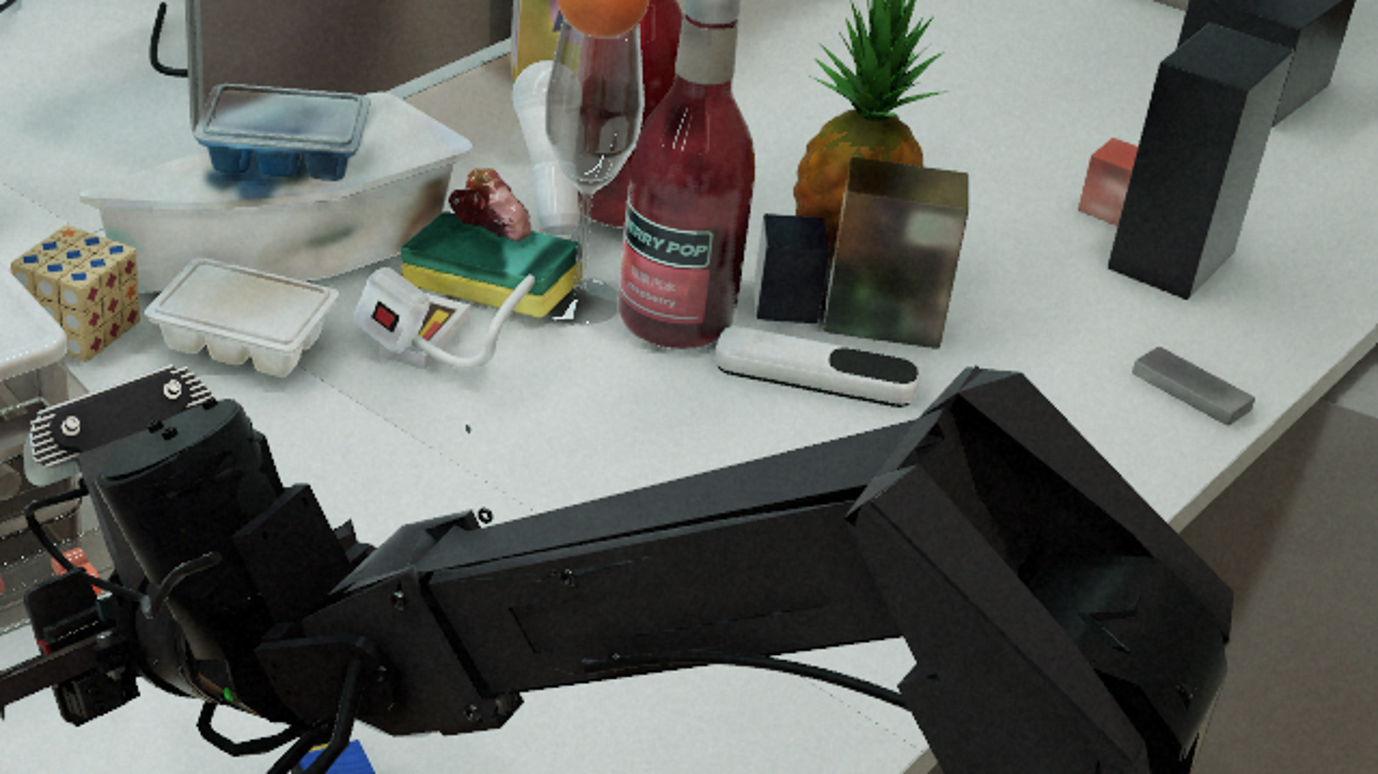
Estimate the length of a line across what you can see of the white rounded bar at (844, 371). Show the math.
Physical size ≈ 13.3 cm
Endpoints: (716, 347), (918, 386)
Apparent size = sqrt((918 - 716)^2 + (386 - 347)^2) = 206 px
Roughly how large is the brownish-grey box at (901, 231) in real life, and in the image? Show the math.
Physical size ≈ 12.0 cm
Endpoints: (883, 340), (912, 166)
Apparent size = sqrt((912 - 883)^2 + (340 - 166)^2) = 176 px
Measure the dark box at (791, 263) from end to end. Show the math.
Physical size ≈ 7.3 cm
Endpoints: (783, 320), (798, 215)
Apparent size = sqrt((798 - 783)^2 + (320 - 215)^2) = 106 px
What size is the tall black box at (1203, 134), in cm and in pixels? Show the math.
Physical size ≈ 18.9 cm
Endpoints: (1158, 288), (1234, 30)
Apparent size = sqrt((1234 - 1158)^2 + (288 - 30)^2) = 269 px
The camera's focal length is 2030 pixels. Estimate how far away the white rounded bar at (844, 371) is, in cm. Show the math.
Depth = focal length * physical size / apparent size = 2030 * 13.3 / 206 = 131.1 cm
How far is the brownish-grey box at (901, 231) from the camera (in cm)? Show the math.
Depth = focal length * physical size / apparent size = 2030 * 12.0 / 176 = 138.4 cm
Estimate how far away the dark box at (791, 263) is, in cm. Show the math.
Depth = focal length * physical size / apparent size = 2030 * 7.3 / 106 = 139.8 cm
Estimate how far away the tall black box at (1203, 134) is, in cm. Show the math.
Depth = focal length * physical size / apparent size = 2030 * 18.9 / 269 = 142.6 cm
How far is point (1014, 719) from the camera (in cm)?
53.7
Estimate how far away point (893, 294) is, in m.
1.364
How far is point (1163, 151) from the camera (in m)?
1.417
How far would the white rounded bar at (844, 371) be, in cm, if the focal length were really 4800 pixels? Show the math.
Depth = focal length * physical size / apparent size = 4800 * 13.3 / 206 = 309.9 cm
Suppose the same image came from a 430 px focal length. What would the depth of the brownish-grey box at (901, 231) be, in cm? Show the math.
Depth = focal length * physical size / apparent size = 430 * 12.0 / 176 = 29.3 cm
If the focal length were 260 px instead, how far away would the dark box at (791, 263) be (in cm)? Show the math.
Depth = focal length * physical size / apparent size = 260 * 7.3 / 106 = 17.9 cm
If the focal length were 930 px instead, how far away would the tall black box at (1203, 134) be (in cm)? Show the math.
Depth = focal length * physical size / apparent size = 930 * 18.9 / 269 = 65.3 cm
